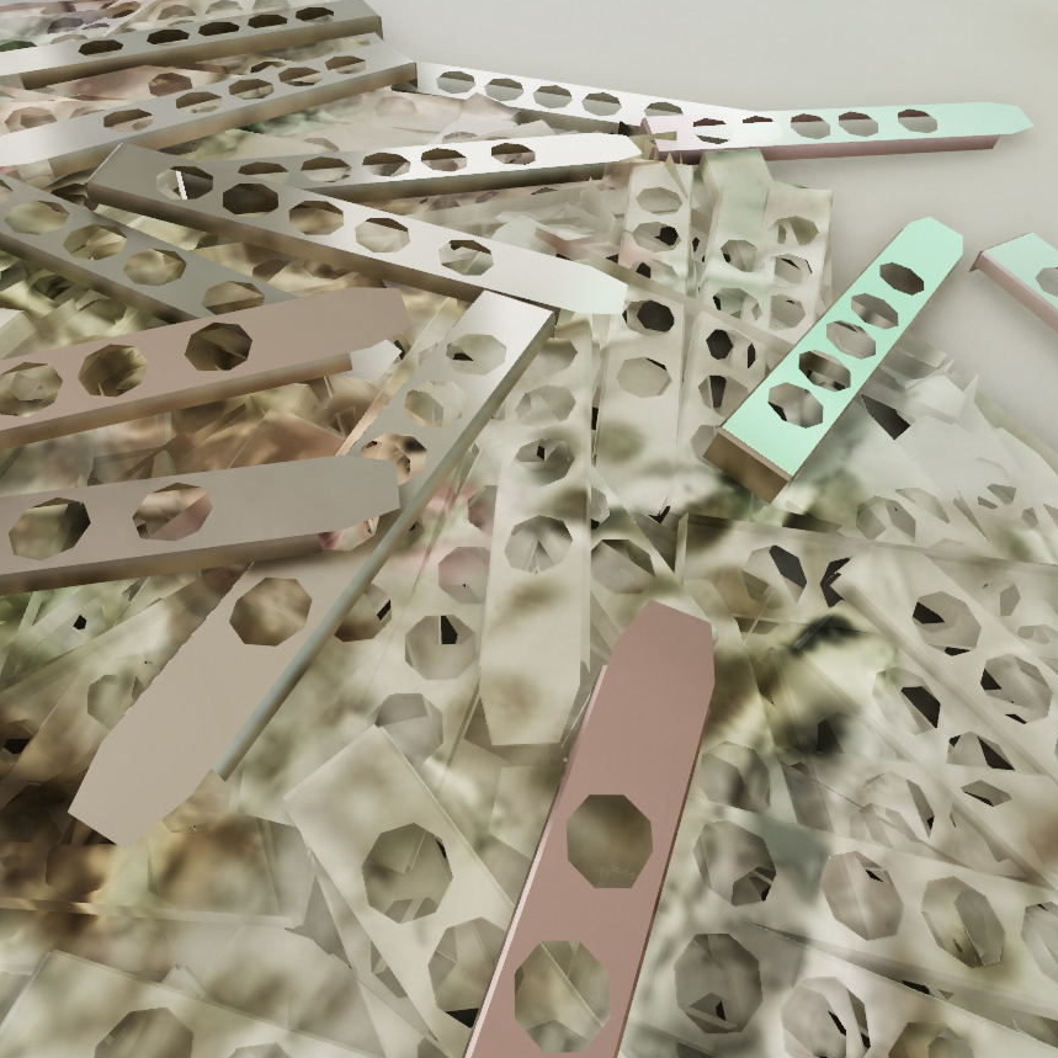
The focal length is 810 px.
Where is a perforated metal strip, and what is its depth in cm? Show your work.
Pixel: (597, 291)
Edge pixels: (93, 173), (624, 303)
Span in pixels = sqrt((624 - 93)^2 + (303 - 173)^2) = 547 px
Real span: about 11.8 cm
Distance from the camera = focal length * real span / span in pixels = 810 * 11.8 / 547 = 17.5 cm
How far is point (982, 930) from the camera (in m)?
0.126
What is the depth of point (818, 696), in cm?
13.9
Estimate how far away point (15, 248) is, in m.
0.168
